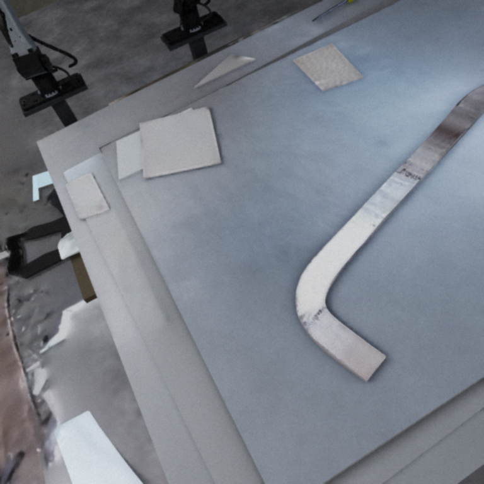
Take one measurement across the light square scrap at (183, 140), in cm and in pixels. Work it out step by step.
Physical size ≈ 19.3 cm
Opposite edges: (141, 150), (214, 134)
Size in the image = √((214 − 141)² + (150 − 134)²) = 75 px
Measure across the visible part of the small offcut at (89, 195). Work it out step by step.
Physical size ≈ 7.5 cm
Opposite edges: (72, 202), (100, 191)
Size in the image = √((100 − 72)² + (202 − 191)²) = 30 px
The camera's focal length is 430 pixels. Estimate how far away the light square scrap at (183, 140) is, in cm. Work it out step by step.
Depth = focal length × physical size / size in the image = 430 × 19.3 / 75 = 110.7 cm
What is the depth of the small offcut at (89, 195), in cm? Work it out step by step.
Depth = focal length × physical size / size in the image = 430 × 7.5 / 30 = 107.5 cm
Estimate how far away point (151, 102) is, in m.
1.246
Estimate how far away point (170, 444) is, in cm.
71.4
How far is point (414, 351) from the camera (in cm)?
71.2
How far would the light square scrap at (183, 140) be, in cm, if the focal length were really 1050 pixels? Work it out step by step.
Depth = focal length × physical size / size in the image = 1050 × 19.3 / 75 = 270.2 cm
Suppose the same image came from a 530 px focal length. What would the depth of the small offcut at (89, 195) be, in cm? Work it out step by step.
Depth = focal length × physical size / size in the image = 530 × 7.5 / 30 = 132.5 cm
